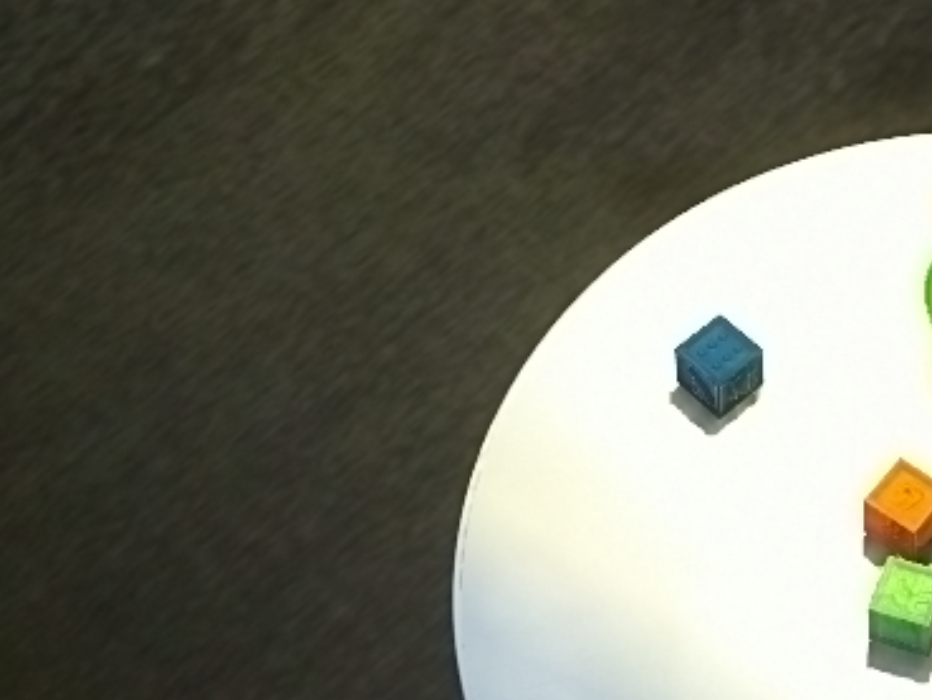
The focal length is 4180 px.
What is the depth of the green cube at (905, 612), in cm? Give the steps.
Actual span ≈ 7.2 cm
Edge pixels: (895, 646), (921, 566)
Apparent span = √((921 - 895)² + (646 - 566)²) = 84 px
Distance from the camera = focal length · actual span / apparent span = 4180 · 7.2 / 84 = 358.3 cm
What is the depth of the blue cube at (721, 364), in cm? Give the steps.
Actual span ≈ 7.2 cm
Edge pixels: (692, 394), (749, 336)
Apparent span = √((749 - 692)² + (394 - 336)²) = 81 px
Distance from the camera = focal length · actual span / apparent span = 4180 · 7.2 / 81 = 371.6 cm
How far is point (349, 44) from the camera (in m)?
5.112
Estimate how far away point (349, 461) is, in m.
4.798
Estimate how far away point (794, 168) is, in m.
3.743
